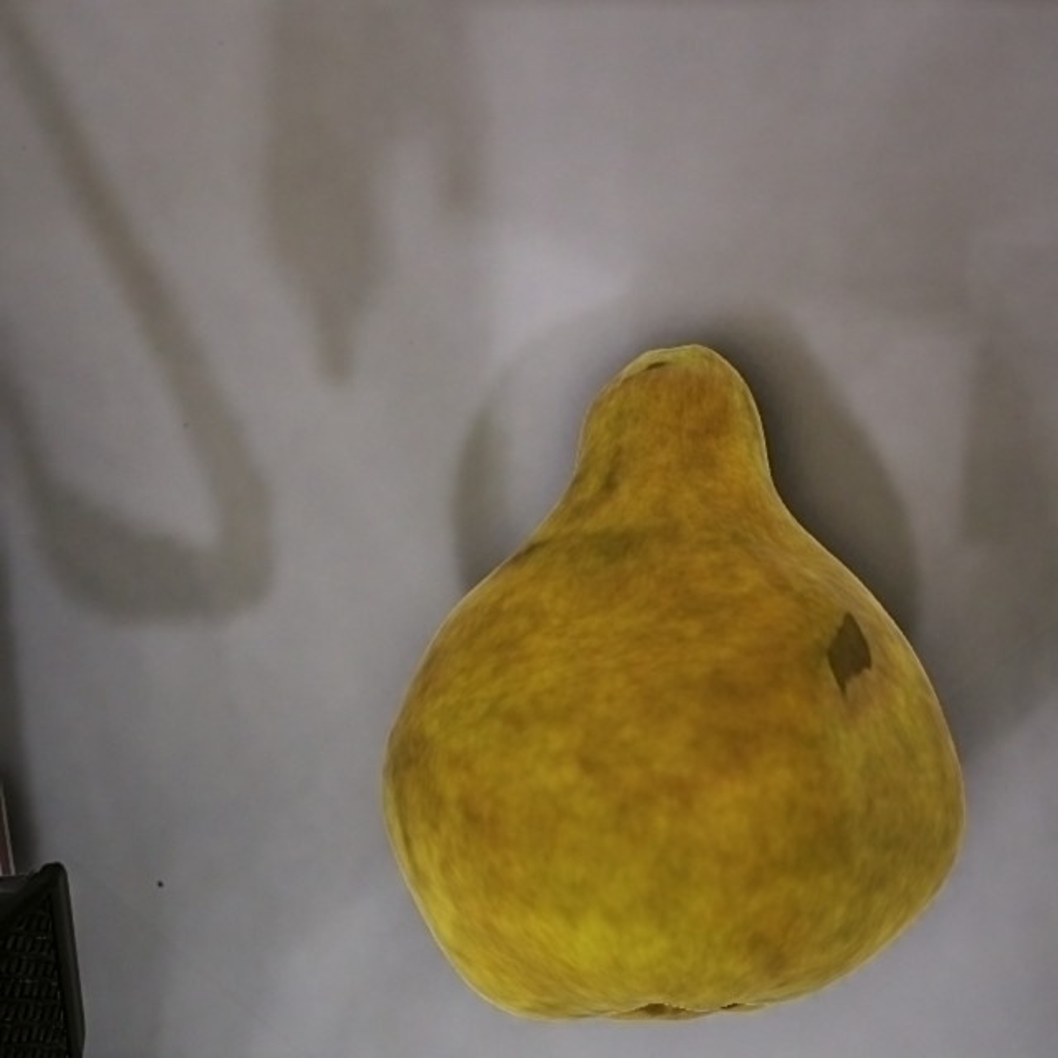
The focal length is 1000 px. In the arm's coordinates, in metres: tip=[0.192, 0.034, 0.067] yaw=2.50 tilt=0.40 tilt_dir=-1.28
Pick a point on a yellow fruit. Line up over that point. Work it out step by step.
Yellow fruit: pixel (703, 700)
Where the gripper would land: (602, 924)
Gap right in the picture ≈ 0.010 m
Gap up in the picture ≈ 0.024 m
Picture right, in the arm's axes = (cos(yaw), sin(yaw)) = (cos(2.50), sin(2.50)) = (-0.801, 0.598)
Picture up, in the arm's axes = (-sin(yaw), cos(yaw)) = (-0.598, -0.801)
Move = gap right × picture right + gap up × picture up = 0.010 × (-0.801, 0.598) + 0.024 × (-0.598, -0.801) = (-0.022, -0.013) m
New position = tip + move = (0.192, 0.034) + (-0.022, -0.013) = (0.170, 0.021) m
Distance to move = √((-0.022)² + (-0.013)²) = 0.026 m
Lined up before the move (within 0.02 m)? 0.026 ≥ 0.02, so no
